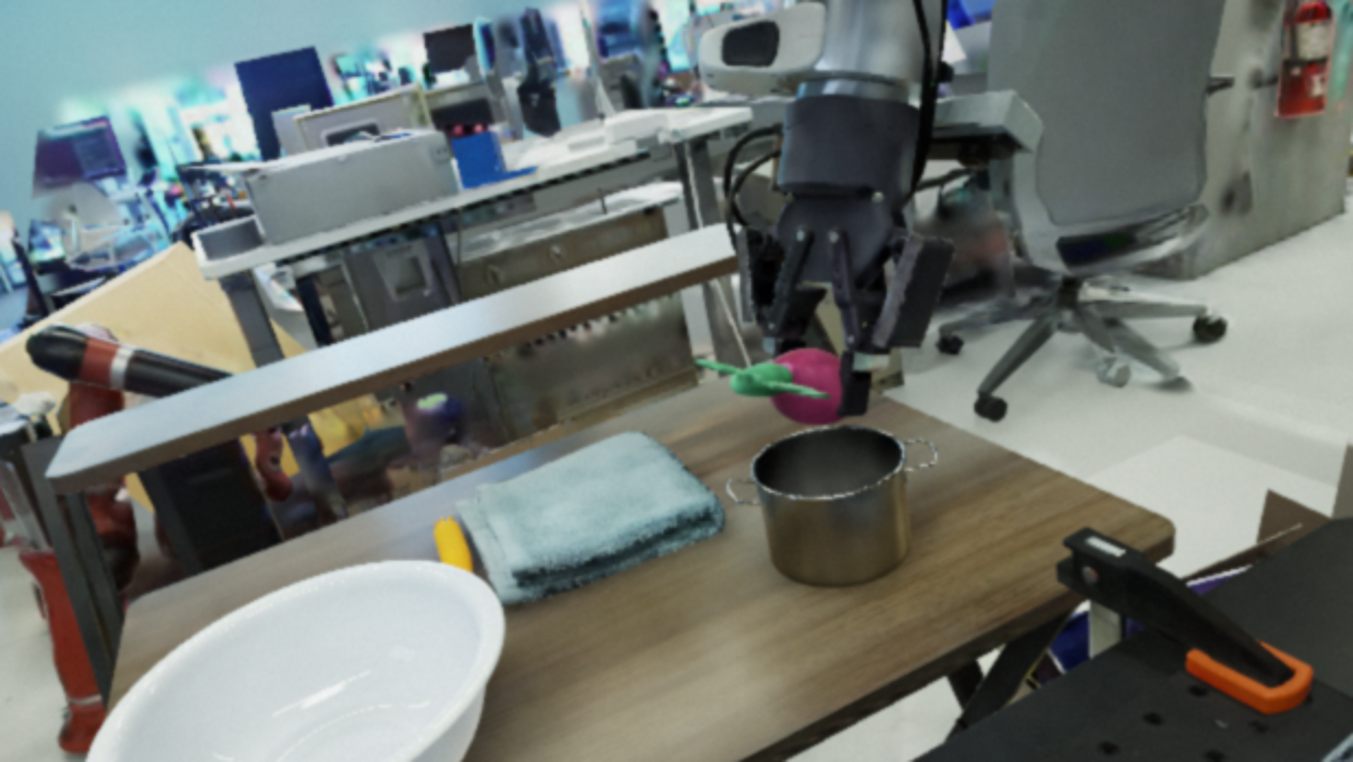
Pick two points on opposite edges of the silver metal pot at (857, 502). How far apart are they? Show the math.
Real span ≈ 11.3 cm
Opposite edges: (731, 479), (910, 524)
Apparent span = sqrt((910 - 731)^2 + (524 - 479)^2) = 185 px
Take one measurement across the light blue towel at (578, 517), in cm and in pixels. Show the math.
Real span ≈ 16.8 cm
Opposite edges: (479, 554), (695, 475)
Apparent span = sqrt((695 - 479)^2 + (554 - 475)^2) = 230 px
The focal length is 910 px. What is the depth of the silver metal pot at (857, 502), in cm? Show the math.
Distance = focal length * real span / apparent span = 910 * 11.3 / 185 = 55.6 cm
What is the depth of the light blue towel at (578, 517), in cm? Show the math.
Distance = focal length * real span / apparent span = 910 * 16.8 / 230 = 66.5 cm
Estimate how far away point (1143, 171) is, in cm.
202.7
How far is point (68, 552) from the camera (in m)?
0.720
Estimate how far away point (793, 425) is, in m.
0.768
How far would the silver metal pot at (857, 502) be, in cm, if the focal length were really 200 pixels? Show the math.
Distance = focal length * real span / apparent span = 200 * 11.3 / 185 = 12.2 cm
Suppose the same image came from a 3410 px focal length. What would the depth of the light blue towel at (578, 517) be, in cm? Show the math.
Distance = focal length * real span / apparent span = 3410 * 16.8 / 230 = 249.1 cm
